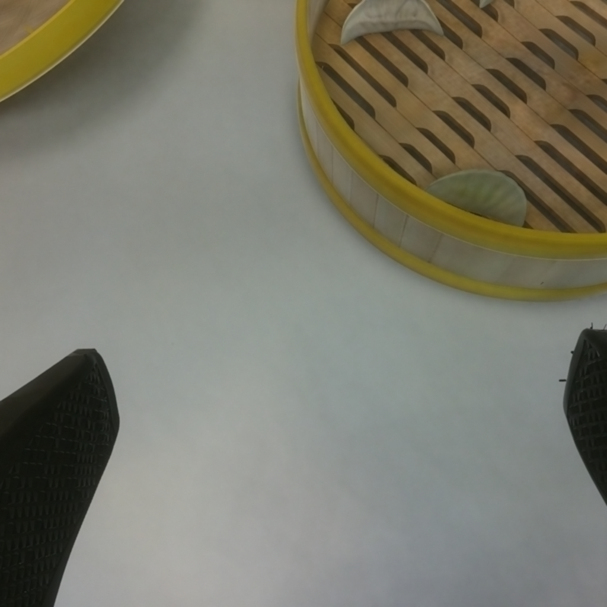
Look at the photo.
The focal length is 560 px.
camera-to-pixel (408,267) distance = 31 centimeters
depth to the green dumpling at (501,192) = 28 centimeters
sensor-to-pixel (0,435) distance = 9 centimeters
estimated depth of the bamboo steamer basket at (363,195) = 28 centimeters
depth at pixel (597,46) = 32 centimeters
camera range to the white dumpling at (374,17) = 32 centimeters
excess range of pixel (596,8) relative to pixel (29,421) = 24 centimeters
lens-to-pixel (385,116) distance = 31 centimeters
